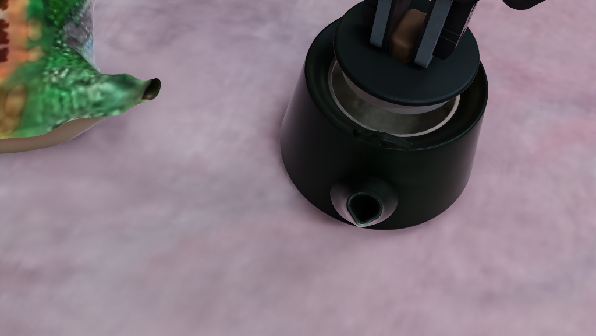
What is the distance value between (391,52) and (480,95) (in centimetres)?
4.7

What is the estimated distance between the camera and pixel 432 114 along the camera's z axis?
0.321 meters

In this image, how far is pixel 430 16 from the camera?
8.55 inches

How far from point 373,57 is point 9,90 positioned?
6.35 inches

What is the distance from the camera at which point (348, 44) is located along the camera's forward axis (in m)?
0.248

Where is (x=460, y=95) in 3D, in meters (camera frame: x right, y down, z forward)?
(0.071, -0.032, 0.267)

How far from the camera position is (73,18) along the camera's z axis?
294mm

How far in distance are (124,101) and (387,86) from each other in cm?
11.6

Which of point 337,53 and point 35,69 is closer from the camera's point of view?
point 337,53

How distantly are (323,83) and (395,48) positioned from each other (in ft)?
0.124

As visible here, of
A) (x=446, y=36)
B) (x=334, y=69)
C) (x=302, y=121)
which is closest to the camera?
(x=446, y=36)

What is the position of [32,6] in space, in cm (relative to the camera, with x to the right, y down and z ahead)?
(-12.3, -7.5, 28.3)

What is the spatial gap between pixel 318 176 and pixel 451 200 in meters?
0.066

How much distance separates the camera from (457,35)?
0.222m

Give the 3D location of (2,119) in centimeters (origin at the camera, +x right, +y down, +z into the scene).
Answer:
(-13.2, -2.1, 27.2)

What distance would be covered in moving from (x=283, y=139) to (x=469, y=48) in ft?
0.318

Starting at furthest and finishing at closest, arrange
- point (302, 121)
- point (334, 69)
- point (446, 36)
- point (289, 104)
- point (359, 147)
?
point (334, 69)
point (289, 104)
point (302, 121)
point (359, 147)
point (446, 36)

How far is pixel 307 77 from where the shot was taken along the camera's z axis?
10.22 inches

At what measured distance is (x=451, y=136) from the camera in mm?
249

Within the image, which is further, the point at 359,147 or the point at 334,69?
the point at 334,69

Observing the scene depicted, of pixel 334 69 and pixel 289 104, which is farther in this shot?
pixel 334 69

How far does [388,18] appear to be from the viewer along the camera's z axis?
22.8 centimetres

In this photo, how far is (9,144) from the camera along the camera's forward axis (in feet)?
0.939
